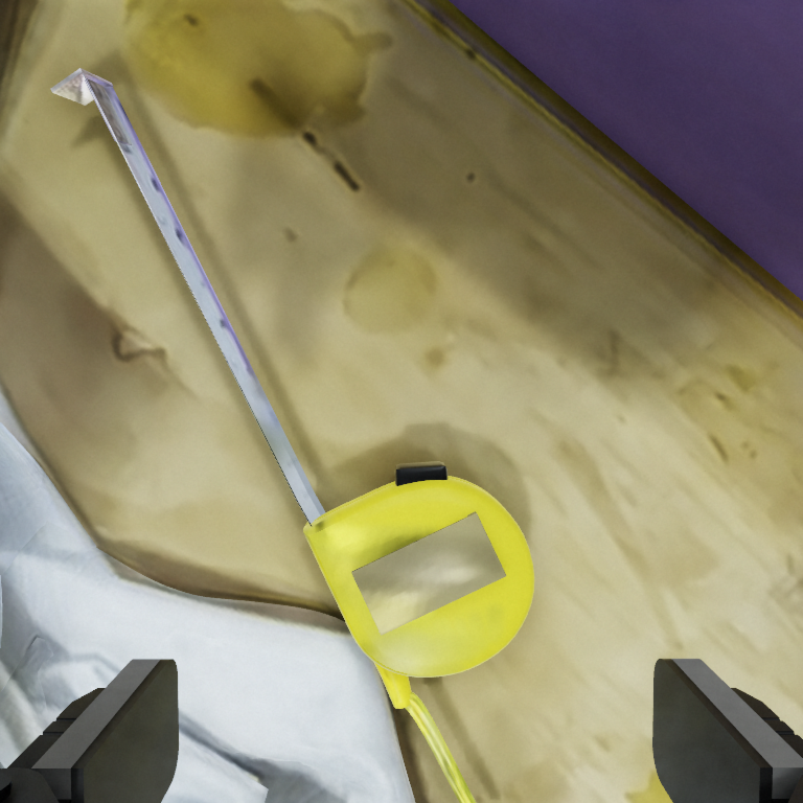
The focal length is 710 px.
How far does the hand need to go straight ahead to be even with the yellow tape measure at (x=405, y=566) in cm?
Answer: 7.1 cm
What horizontal-and-vertical displacement aligns the gripper with the surface at (x=756, y=120) in cm?
Answer: right by 8.3 cm; up by 12.1 cm
Is the fingertip distance to the surface at (x=403, y=616) shorter than 3 cm?
Answer: no
What forward distance along the gripper's pointing direction separates the fingertips from the surface at (x=756, y=120) in cm?
Answer: 4.4 cm
Along the viewing direction, how far away is the surface at (x=33, y=619) in cm?
Answer: 20.8 cm
In the left-right direction, how far is the surface at (x=33, y=619) from the fingers in cm?
Answer: left by 11.1 cm
